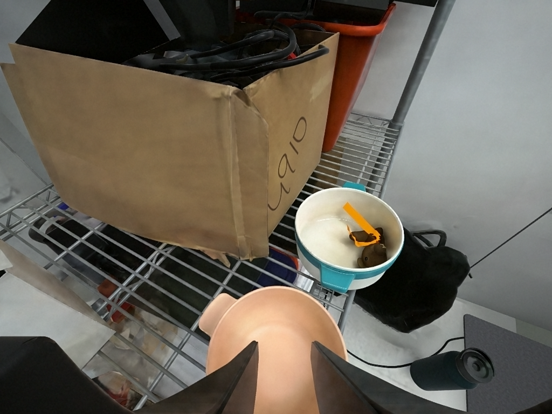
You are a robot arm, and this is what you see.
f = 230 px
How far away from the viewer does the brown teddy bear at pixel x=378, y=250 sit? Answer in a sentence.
As far as I can tell, the brown teddy bear at pixel x=378, y=250 is 28.0 cm from the camera.

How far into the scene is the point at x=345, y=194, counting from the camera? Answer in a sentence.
In this image, the depth of the point at x=345, y=194 is roughly 32.0 cm.

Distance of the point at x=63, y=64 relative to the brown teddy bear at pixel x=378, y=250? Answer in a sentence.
The actual distance between the brown teddy bear at pixel x=378, y=250 and the point at x=63, y=64 is close to 40.1 cm.

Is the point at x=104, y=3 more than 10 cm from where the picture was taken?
Yes

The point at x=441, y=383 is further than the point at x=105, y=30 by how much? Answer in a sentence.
Subtracting the depth of the point at x=105, y=30 from that of the point at x=441, y=383 gives 48.1 cm.

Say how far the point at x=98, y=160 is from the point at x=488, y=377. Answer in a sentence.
The point at x=488, y=377 lies at a distance from the point at x=98, y=160 of about 94.3 cm.

